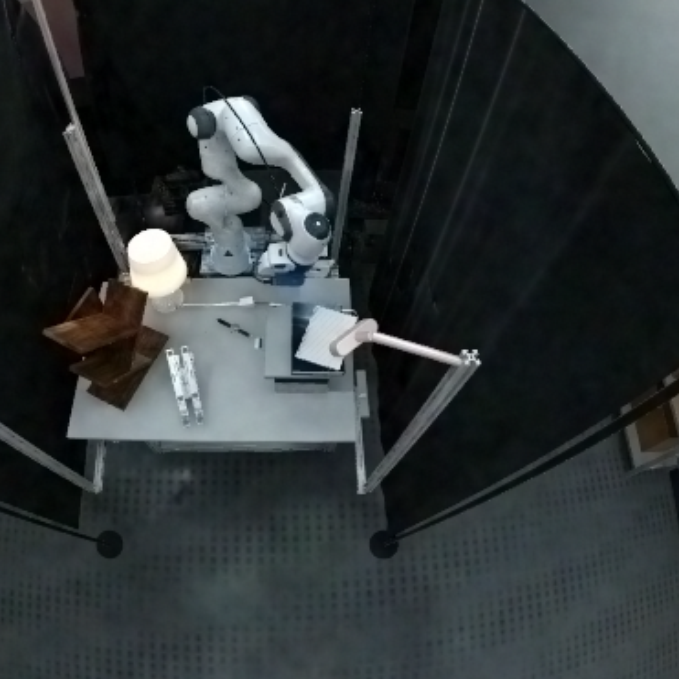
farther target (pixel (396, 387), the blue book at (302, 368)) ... pixel (396, 387)
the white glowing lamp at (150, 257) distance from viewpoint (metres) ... 1.30
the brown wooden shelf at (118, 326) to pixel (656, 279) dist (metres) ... 1.26
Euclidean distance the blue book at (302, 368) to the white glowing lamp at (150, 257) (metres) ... 0.56
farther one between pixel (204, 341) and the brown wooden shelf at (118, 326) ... pixel (204, 341)
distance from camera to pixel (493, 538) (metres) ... 2.09
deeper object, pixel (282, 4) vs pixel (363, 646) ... pixel (363, 646)
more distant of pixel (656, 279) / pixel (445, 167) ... pixel (445, 167)
